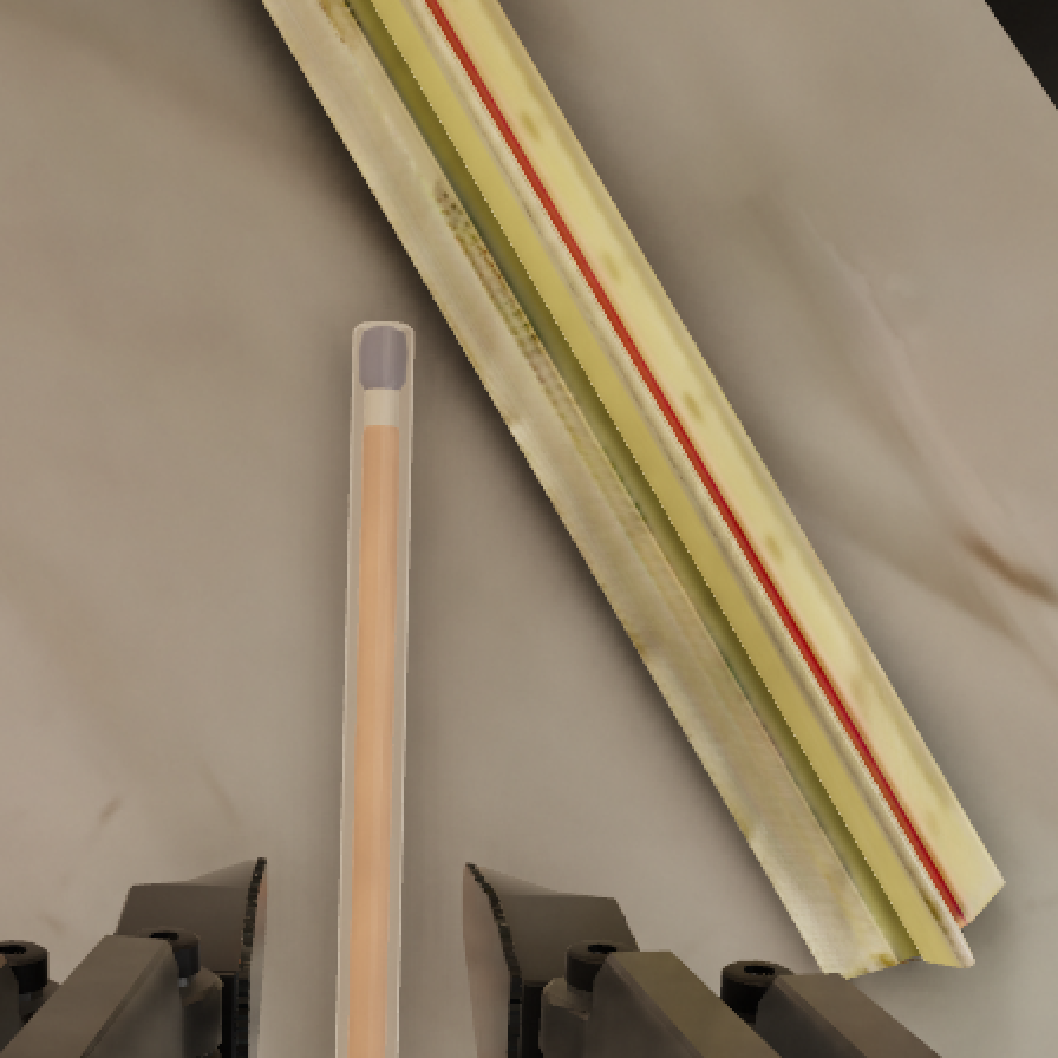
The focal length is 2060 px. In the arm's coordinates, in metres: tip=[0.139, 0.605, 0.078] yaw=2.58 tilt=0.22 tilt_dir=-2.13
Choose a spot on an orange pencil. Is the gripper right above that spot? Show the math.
Orange pencil: pixel (355, 1049)
Where the gripper would land: (362, 880)
Gap right in the picture ≈ -0.001 m
Gap up in the picture ≈ -0.021 m
Picture right, in the arm's axes = (cos(yaw), sin(yaw)) = (cos(2.58), sin(2.58)) = (-0.846, 0.533)
Picture up, in the arm's axes = (-sin(yaw), cos(yaw)) = (-0.533, -0.846)
Move = gap right × picture right + gap up × picture up = -0.001 × (-0.846, 0.533) + (-0.021) × (-0.533, -0.846) = (0.012, 0.017) m
New position = tip + move = (0.139, 0.605) + (0.012, 0.017) = (0.151, 0.622) m
Distance to move = √(0.012² + 0.017²) = 0.021 m
Lined up (within 0.02 m)? 0.021 ≥ 0.02, so no
